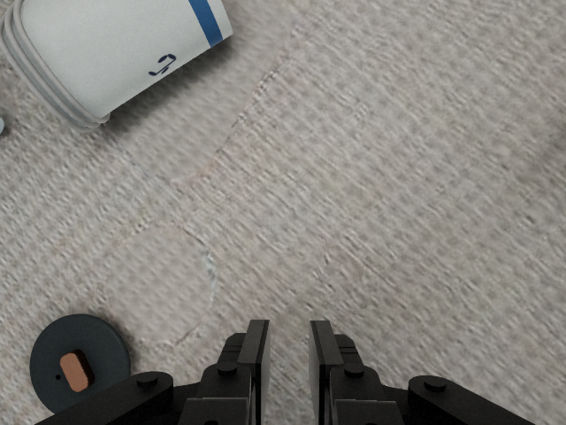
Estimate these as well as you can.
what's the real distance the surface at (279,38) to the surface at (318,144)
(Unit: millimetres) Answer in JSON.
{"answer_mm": 66}

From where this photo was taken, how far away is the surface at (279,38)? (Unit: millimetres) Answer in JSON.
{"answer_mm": 247}

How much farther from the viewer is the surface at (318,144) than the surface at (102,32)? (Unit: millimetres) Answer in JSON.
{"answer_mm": 46}

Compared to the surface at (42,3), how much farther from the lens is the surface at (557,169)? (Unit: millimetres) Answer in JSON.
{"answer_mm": 32}

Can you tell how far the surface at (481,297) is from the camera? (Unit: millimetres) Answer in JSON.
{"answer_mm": 231}

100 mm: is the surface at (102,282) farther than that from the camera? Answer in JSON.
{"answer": true}

